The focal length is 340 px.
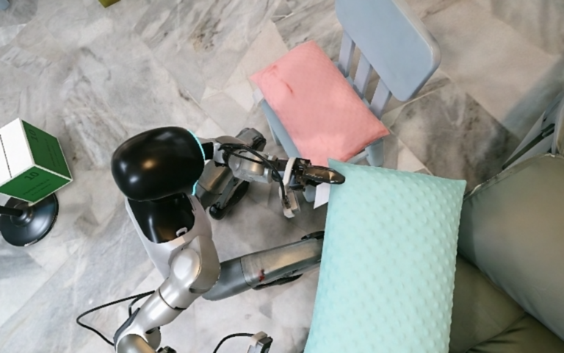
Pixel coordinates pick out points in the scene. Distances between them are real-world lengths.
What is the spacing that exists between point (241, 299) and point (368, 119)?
2.528 ft

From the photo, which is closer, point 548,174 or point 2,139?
point 548,174

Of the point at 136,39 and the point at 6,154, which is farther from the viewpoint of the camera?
the point at 136,39

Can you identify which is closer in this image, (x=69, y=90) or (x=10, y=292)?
(x=10, y=292)

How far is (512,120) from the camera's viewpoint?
1.244m

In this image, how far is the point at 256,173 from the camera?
67.6 cm

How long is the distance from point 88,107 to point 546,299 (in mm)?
1820

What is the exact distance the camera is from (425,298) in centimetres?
54.0

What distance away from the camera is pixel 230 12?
1.642 meters

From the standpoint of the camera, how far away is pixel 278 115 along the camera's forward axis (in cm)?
104.9

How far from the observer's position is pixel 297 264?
89.9 centimetres

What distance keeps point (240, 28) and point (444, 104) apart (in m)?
0.967

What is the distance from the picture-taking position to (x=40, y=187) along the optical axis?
145.2cm

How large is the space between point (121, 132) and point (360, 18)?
1.177 m

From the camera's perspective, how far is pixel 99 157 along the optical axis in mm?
1536

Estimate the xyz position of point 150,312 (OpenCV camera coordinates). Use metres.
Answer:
(-0.243, 0.252, 0.632)

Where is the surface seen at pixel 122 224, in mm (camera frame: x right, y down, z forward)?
(-663, 200, 1416)
